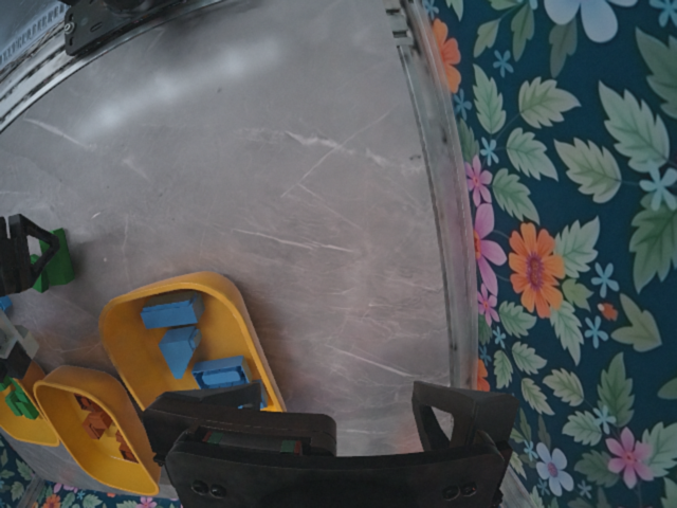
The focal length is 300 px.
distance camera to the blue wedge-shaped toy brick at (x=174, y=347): 275 mm
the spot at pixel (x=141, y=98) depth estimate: 233 mm
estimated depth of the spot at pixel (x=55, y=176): 234 mm
